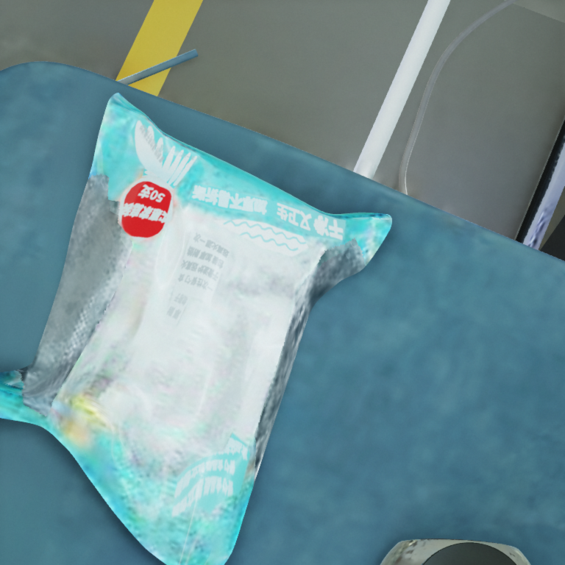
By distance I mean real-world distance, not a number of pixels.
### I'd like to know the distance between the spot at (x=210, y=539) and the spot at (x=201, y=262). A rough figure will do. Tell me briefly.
Straight line: 6 inches.

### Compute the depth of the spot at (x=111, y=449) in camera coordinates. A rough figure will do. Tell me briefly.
Somewhere near 43 inches.

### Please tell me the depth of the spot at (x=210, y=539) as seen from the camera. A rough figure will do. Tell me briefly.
44 inches from the camera.

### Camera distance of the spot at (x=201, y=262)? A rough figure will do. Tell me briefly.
Approximately 44 inches.

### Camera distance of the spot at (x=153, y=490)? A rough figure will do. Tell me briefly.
About 43 inches from the camera.

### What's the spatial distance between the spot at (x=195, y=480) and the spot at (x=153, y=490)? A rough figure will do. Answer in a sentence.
It's about 1 inch.

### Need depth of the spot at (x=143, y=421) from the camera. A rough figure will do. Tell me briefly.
Somewhere near 43 inches.

